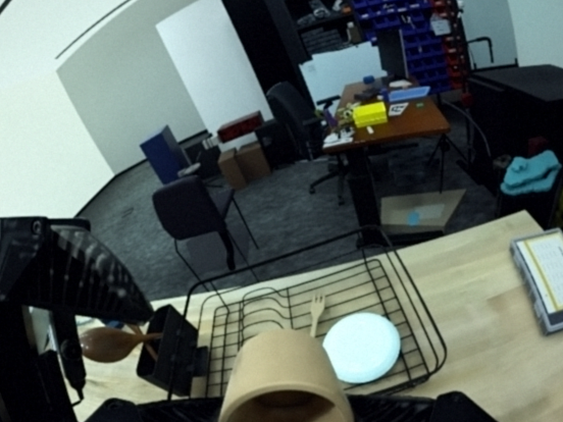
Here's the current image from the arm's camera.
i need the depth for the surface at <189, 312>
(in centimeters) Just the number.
61.1
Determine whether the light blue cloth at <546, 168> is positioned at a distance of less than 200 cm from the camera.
Yes.
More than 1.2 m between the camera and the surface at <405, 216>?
Yes.
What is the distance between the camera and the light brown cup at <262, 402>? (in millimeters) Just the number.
137
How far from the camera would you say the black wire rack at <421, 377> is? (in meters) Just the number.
0.246
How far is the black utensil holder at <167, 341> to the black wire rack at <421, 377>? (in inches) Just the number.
15.2
